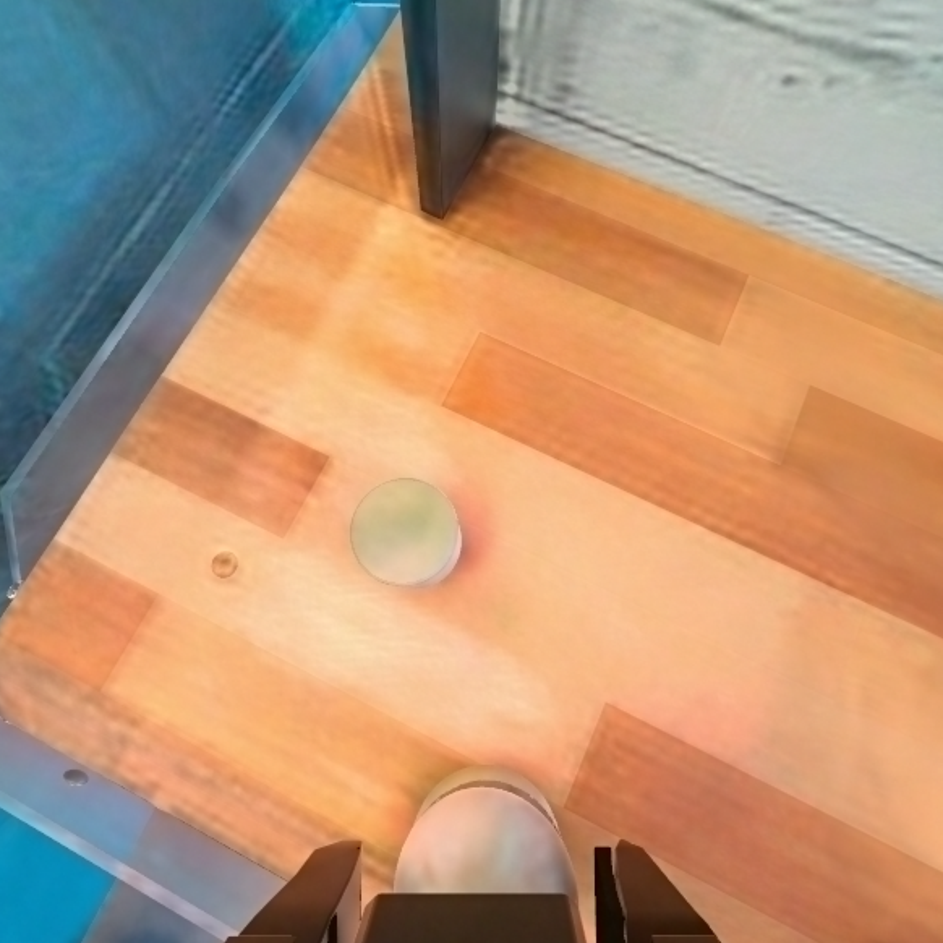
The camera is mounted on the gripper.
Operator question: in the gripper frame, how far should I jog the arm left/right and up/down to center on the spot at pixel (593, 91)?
Right 1.5 in / up 8.6 in.

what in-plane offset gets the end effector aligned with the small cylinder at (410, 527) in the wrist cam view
Left 0.7 in / up 3.2 in.

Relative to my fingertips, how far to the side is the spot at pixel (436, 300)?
Left 0.6 in.

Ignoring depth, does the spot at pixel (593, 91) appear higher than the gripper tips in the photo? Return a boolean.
True.

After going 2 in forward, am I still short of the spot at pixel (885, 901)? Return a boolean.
False

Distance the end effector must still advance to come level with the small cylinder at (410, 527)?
0.5 in.

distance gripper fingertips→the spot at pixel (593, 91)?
8.8 in.

